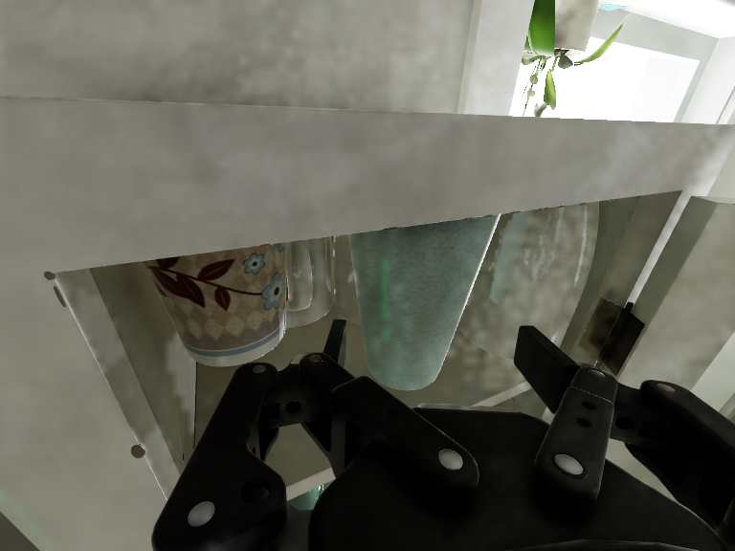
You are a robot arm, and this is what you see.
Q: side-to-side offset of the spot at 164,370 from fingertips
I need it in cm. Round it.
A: left by 16
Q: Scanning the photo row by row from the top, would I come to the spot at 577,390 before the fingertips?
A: Nope
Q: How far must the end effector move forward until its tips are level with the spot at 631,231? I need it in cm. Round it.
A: 7
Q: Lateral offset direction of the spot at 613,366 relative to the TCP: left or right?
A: right
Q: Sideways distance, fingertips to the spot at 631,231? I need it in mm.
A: right by 157
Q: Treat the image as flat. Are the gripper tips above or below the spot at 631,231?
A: Below
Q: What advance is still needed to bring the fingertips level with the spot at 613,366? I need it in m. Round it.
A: 0.06
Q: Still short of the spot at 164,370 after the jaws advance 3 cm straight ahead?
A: Nope
